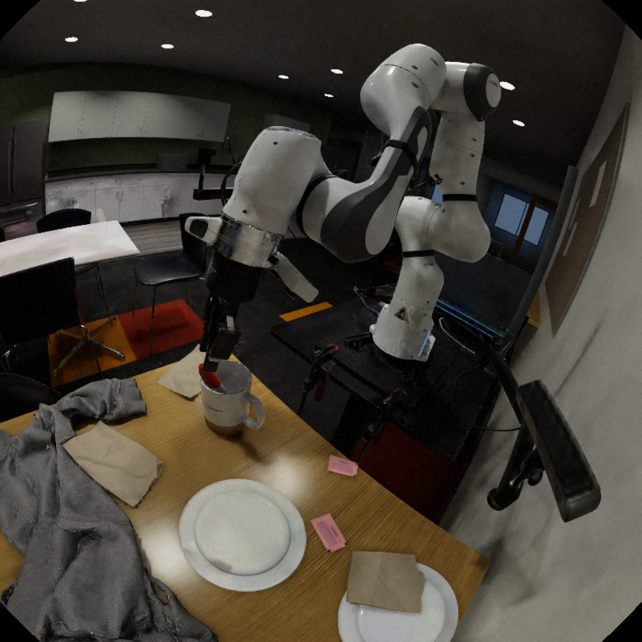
Prompt: Would you say the beige napkin located at (112, 450) sits under 23 cm away from the camera?
[A] No [B] Yes
Response: [A]

Prompt: Would you say the large white plate located at (215, 531) sits under 53 cm away from the camera?
[A] No [B] Yes
Response: [B]

Prompt: Would you say the spot at (381, 482) sits under 310 cm away from the camera?
[A] Yes [B] No
Response: [A]

Prompt: Would you say the white mug located at (215, 408) sits under 30 cm away from the camera?
[A] Yes [B] No
Response: [B]

